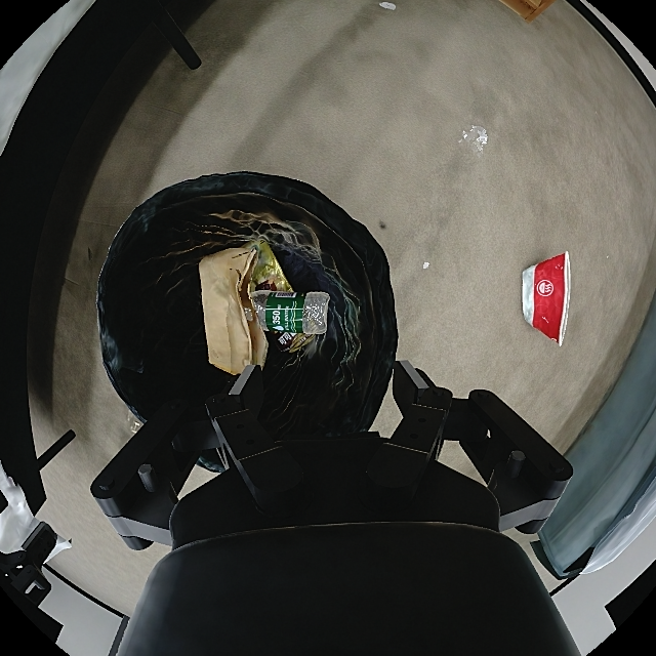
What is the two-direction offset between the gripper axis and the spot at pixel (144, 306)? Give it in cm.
18.5 cm left, then 2.3 cm up

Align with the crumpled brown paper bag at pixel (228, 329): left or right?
left

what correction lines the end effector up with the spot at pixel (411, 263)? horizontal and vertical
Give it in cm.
14.8 cm right, then 5.3 cm up

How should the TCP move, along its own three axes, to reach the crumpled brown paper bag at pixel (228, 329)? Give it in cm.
12.3 cm left, then 2.5 cm down, then 19.9 cm forward

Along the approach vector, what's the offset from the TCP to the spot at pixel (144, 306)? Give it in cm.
approximately 11.0 cm

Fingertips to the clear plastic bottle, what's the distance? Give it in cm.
approximately 24.3 cm

